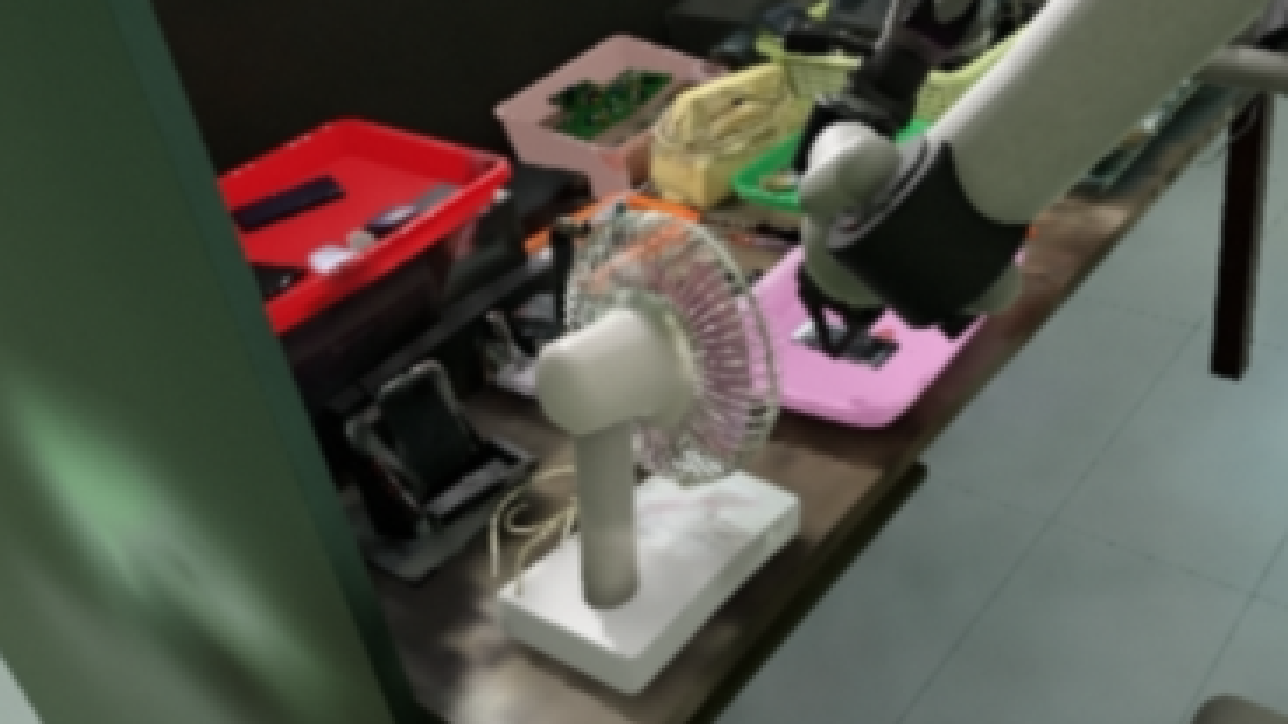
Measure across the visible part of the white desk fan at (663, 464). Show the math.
Physical span: about 33.0 cm
Edges: (625, 692), (704, 227)
Apparent span = sqrt((704 - 625)^2 + (692 - 227)^2) = 472 px
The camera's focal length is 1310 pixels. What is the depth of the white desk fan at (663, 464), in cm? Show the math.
Depth = focal length * physical span / apparent span = 1310 * 33.0 / 472 = 91.6 cm
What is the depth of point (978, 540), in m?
1.988
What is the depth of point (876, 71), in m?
1.215
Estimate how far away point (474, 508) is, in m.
1.052
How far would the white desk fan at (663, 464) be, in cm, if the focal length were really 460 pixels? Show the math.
Depth = focal length * physical span / apparent span = 460 * 33.0 / 472 = 32.2 cm
